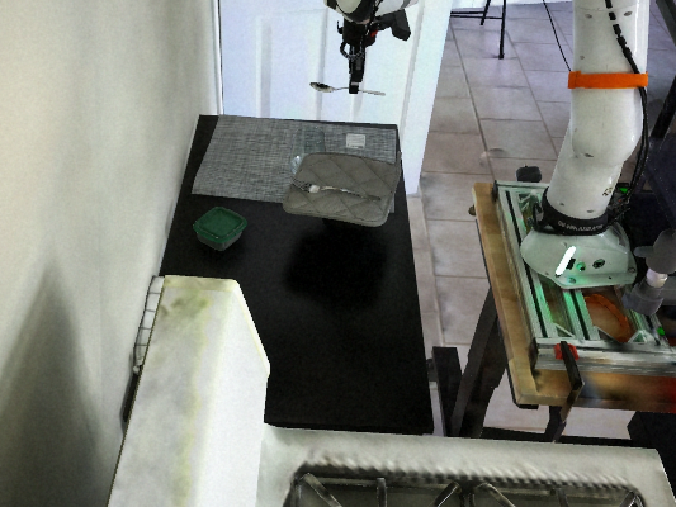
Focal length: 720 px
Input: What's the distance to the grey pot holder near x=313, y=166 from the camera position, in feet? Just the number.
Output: 4.8
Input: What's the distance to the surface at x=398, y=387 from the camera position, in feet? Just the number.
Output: 4.0
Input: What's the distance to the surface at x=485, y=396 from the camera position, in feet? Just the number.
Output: 5.4
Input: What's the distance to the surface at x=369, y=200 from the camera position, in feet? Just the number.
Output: 4.6
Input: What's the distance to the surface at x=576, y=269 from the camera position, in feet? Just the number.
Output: 4.5
